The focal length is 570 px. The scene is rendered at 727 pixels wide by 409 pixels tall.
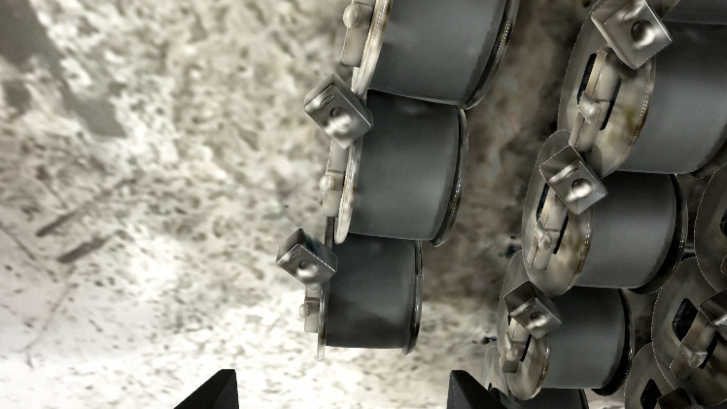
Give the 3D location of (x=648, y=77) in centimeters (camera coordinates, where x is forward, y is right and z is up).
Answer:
(9.1, 4.6, 2.0)

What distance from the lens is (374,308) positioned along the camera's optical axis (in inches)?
4.68

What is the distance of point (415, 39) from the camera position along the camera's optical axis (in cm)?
9.0

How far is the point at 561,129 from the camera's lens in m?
0.124

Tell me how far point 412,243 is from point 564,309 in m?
0.037

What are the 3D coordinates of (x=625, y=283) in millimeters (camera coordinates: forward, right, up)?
(118, 54, -16)

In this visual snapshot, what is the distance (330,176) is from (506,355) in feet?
0.202

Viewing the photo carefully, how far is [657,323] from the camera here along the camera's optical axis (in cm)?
15.6

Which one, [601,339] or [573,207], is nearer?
[573,207]

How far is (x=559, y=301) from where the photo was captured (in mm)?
127

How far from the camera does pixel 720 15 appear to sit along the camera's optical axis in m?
0.093

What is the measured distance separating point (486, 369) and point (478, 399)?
7.3 centimetres

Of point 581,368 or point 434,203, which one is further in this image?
point 581,368

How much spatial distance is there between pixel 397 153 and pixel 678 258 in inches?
2.31

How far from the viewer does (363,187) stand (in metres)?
0.103

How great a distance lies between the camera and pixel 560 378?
13.0cm

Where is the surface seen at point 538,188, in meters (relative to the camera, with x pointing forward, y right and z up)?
(0.131, 0.040, 0.004)

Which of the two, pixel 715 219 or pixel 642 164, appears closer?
pixel 642 164

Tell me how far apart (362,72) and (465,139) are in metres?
0.024

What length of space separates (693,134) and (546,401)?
7.8 centimetres

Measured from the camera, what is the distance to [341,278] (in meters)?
0.118
